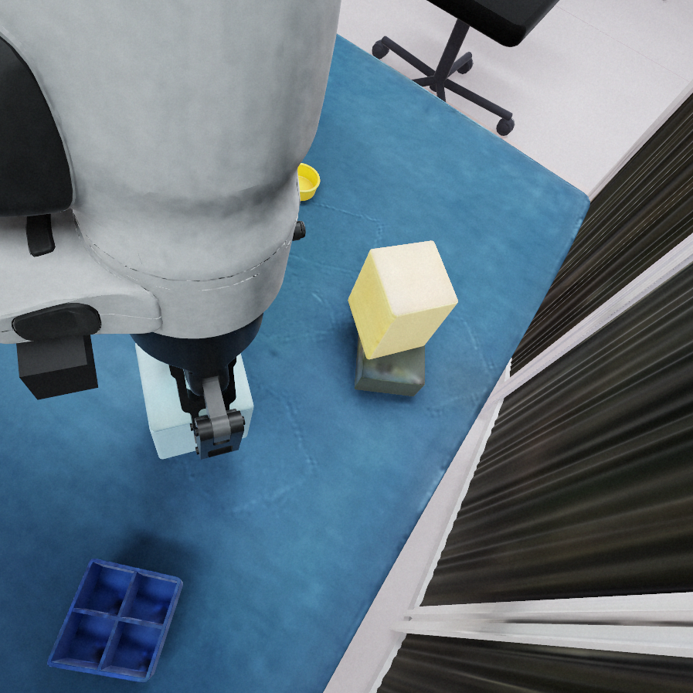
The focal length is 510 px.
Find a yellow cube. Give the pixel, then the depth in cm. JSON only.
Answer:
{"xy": [413, 307], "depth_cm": 43.3}

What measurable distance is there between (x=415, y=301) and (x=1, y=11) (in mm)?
357

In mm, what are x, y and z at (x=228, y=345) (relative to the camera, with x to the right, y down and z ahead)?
(-59, -1, 254)

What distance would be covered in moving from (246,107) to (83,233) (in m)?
0.09

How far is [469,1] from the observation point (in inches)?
56.40

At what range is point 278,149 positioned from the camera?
146 mm

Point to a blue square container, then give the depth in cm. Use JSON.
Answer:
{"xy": [127, 640], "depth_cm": 35.4}

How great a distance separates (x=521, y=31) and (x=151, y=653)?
1.65 metres

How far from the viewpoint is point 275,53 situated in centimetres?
11.9

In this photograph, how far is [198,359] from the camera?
255 mm

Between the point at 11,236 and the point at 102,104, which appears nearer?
the point at 102,104

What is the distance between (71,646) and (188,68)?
0.39m

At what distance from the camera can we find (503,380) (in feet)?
4.26

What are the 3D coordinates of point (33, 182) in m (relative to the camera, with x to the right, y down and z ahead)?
(-0.085, -0.045, 0.136)

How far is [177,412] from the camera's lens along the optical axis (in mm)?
341

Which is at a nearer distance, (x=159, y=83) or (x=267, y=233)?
(x=159, y=83)

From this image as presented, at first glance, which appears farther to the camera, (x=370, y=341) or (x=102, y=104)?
(x=370, y=341)

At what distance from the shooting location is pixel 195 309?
20.0 cm

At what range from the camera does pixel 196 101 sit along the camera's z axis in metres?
0.12
